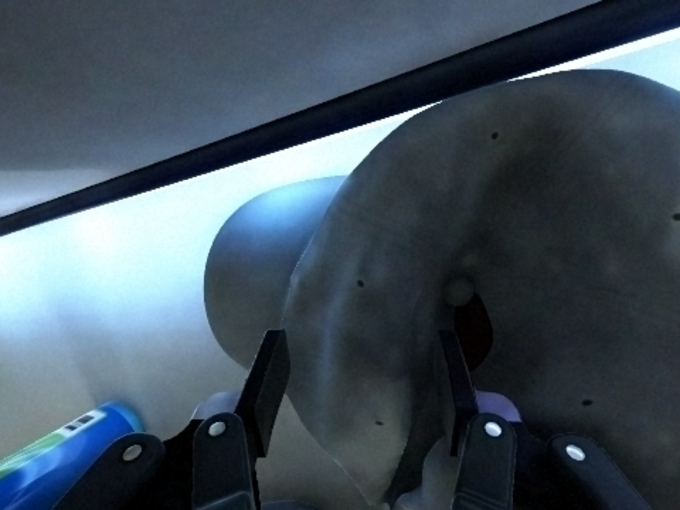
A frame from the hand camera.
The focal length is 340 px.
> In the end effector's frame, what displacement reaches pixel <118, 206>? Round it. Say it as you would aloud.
twenty centimetres to the left, zero centimetres up, fifteen centimetres forward
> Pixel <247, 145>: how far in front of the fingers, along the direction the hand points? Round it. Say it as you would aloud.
five centimetres
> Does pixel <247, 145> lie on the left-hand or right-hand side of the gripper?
left
